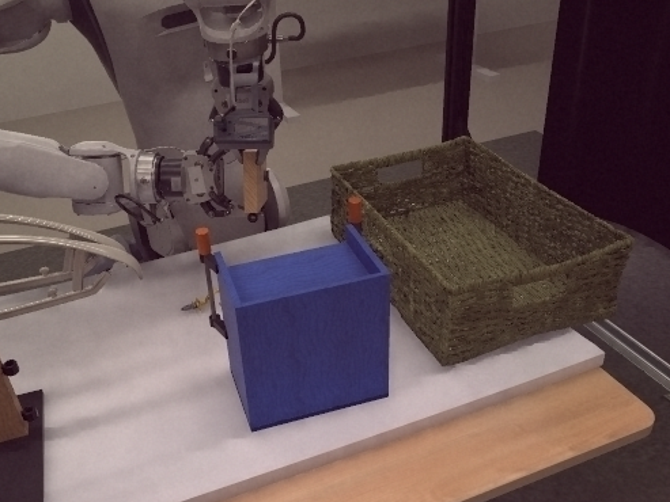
[INFO] extra camera distance the green woven basket at [428, 318] compared to the point at [307, 495]: 14.3 cm
[INFO] the wooden board at [257, 172]/the point at [253, 451] closer to camera: the point at [253, 451]
[INFO] depth of the blue box at [306, 357]: 74.9 cm
[INFO] depth reading for the point at [310, 464]: 75.2 cm
[INFO] the point at [238, 273] observed depth: 77.9 cm
[INFO] the point at [484, 423] depth estimate: 81.5 cm
[INFO] the point at [248, 83] depth estimate: 76.8 cm
[INFO] distance between the point at [593, 189] and the blue box at [306, 357]: 196.4 cm
